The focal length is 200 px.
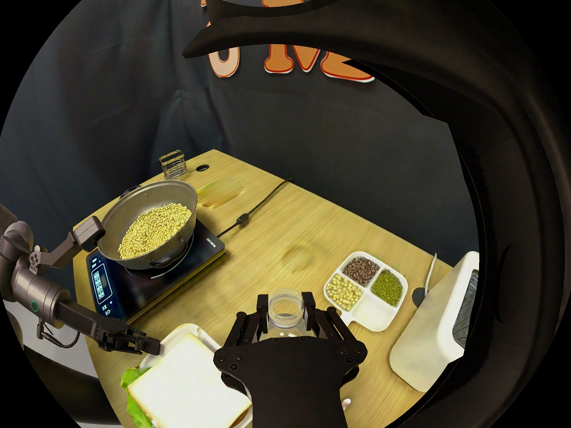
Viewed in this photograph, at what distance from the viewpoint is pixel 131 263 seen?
0.31m

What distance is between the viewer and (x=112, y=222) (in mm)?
399

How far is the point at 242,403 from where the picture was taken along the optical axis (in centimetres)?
13.5

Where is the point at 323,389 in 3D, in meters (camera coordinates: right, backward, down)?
(0.019, -0.073, 0.087)

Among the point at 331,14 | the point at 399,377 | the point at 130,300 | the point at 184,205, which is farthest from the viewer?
the point at 184,205

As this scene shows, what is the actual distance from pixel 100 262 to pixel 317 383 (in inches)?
22.78

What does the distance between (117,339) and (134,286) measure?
0.24 metres

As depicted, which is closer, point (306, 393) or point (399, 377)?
point (306, 393)

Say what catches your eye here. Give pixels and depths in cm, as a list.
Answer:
- white divided dish (365, 314): 35.5 cm
- soybeans (347, 300): 37.4 cm
- metal pot (146, 194): 48.4 cm
- reddish-brown beans (354, 267): 43.7 cm
- metal wire basket (184, 173): 74.1 cm

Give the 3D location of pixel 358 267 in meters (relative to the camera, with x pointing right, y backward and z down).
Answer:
(0.166, -0.433, 0.123)

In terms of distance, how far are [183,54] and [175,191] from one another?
1.884ft

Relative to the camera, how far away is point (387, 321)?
1.085ft

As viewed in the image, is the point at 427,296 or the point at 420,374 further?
the point at 427,296

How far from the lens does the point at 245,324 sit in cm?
13.1

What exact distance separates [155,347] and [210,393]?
0.09 metres

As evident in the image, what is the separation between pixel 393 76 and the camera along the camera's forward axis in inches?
0.48

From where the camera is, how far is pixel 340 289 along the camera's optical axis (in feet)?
1.28

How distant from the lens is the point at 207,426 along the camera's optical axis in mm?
109
